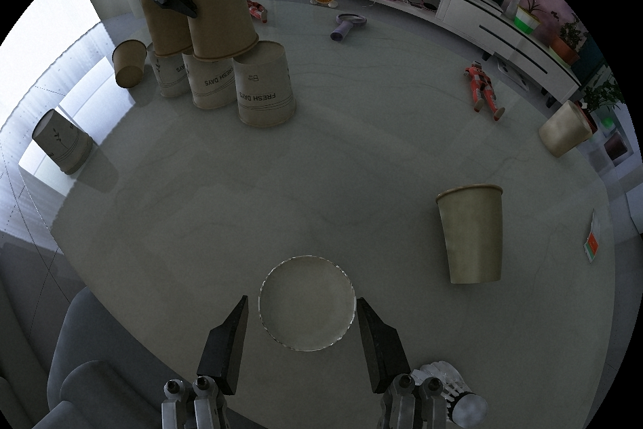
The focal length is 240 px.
How far across, left or right, is the brown cup at 462,210 from the jaws? 14 cm right.
How far forward is the paper cup at 64,142, measured from the fingertips along where the gripper points? Roughly 13 cm.
Along the approach direction, how far must the gripper still advance to reach the brown cup at 462,210? Roughly 5 cm.
What's the vertical misalignment between the gripper heading and the paper cup at 64,142, seen in the wrist cam? 12 cm up.
Determine if the end effector, advanced 0.7 cm along its pointing direction, would still be short of the spot at pixel 473,276. Return a boolean. True
alignment move for the spot at pixel 473,242? 14 cm right / 2 cm up.
would 7 cm of forward travel leave the gripper short of the spot at pixel 473,242
Return a boolean. False
Lateral shift needed to align the end effector with the paper cup at 64,142? 34 cm left.
